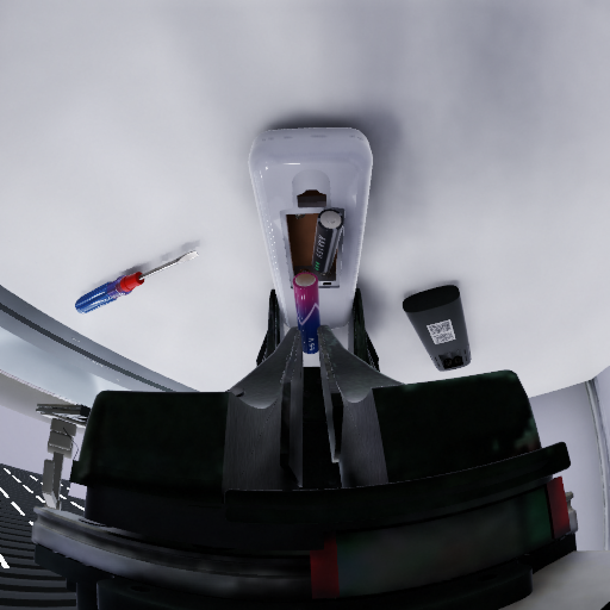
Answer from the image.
### Along the viewing direction, how far away is the spot at pixel (11, 360)? Roughly is fine. Reply in plain English.
The spot at pixel (11, 360) appears at a camera distance of 39cm.

### In terms of distance from the camera, by what margin does the spot at pixel (408, 294) exceed the spot at pixel (209, 450)? Roughly is fine. Reply in plain English.
The difference in camera distance, the spot at pixel (408, 294) minus the spot at pixel (209, 450), is 18cm.

### Quick one: how much further out is the spot at pixel (230, 159) than the spot at pixel (107, 44)? Roughly is fine. Reply in plain English.
With the spot at pixel (107, 44) set to zero depth, the spot at pixel (230, 159) sits at 5cm.

### What is the distance between the spot at pixel (107, 44) and the spot at pixel (415, 309), measured point to point? Roughly is fine. Reply in plain English.
The straight-line distance between the spot at pixel (107, 44) and the spot at pixel (415, 309) is 22cm.

### Calculate the distance from the spot at pixel (230, 159) to the spot at pixel (408, 294). Roughly is fine. Reply in plain English.
The Euclidean distance from the spot at pixel (230, 159) to the spot at pixel (408, 294) measures 15cm.

### Please compute the straight-line distance between the spot at pixel (11, 360) and the spot at pixel (209, 450). Roughly is fine. Reply in plain English.
distance from the spot at pixel (11, 360) to the spot at pixel (209, 450) is roughly 64cm

### What's the camera depth reading for the spot at pixel (415, 309)? Roughly is fine. Reply in plain English.
In camera coordinates, the spot at pixel (415, 309) has a depth of 20cm.

### What depth would a depth sensor at the camera report for the spot at pixel (442, 17)? Roughly is fine. Reply in plain English.
The spot at pixel (442, 17) appears at a camera distance of 6cm.

